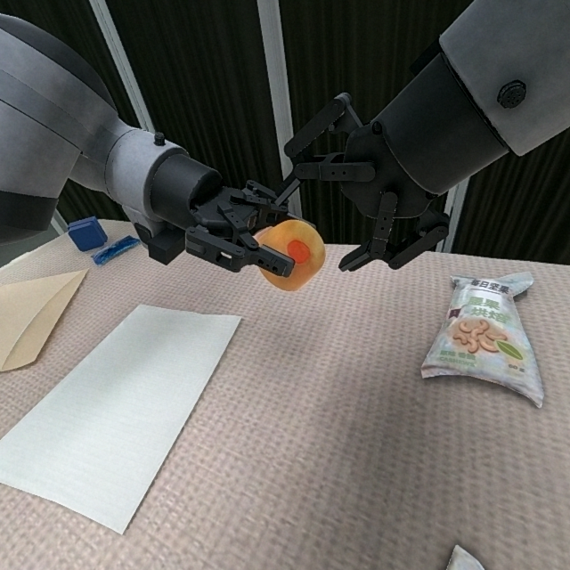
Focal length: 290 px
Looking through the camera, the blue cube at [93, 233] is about 74 cm away.
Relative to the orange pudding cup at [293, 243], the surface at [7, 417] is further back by 11 cm.
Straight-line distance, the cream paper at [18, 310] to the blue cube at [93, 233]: 24 cm.
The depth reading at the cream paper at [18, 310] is 59 cm.
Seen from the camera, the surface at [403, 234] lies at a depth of 107 cm.
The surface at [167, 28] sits 86 cm from the camera.
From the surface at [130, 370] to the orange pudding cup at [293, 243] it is 32 cm.
